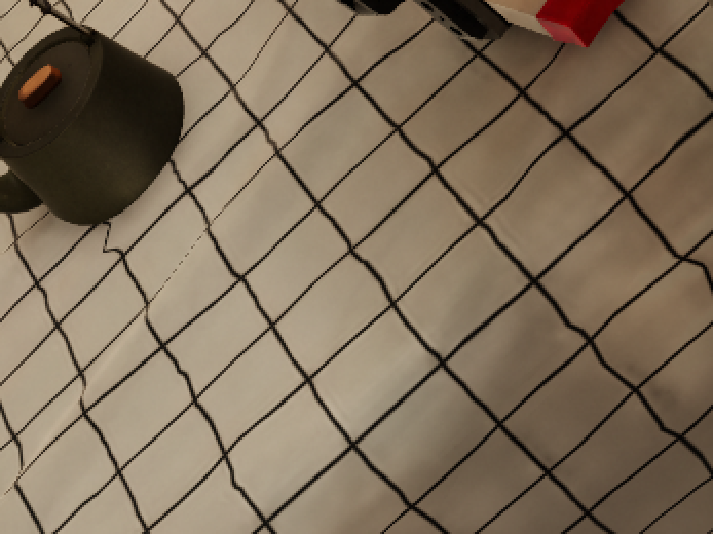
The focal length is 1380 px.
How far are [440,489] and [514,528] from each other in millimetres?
48

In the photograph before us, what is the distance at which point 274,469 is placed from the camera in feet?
1.80

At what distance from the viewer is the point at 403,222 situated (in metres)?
0.58

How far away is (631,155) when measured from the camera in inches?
20.85

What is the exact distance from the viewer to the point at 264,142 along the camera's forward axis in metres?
0.65

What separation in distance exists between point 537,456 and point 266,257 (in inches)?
5.84

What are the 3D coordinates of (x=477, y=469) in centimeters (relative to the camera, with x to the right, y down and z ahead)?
(4.9, 8.2, 55.7)

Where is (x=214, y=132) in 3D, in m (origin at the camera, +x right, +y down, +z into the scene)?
(-0.070, -0.066, 0.675)

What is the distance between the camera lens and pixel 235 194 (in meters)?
0.64

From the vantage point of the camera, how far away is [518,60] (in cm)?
58.5

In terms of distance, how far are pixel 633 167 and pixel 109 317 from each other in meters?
0.27

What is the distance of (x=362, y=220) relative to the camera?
23.21 inches

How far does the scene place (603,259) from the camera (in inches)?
21.10

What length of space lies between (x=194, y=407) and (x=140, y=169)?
148 mm

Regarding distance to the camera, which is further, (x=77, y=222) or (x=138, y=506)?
(x=77, y=222)
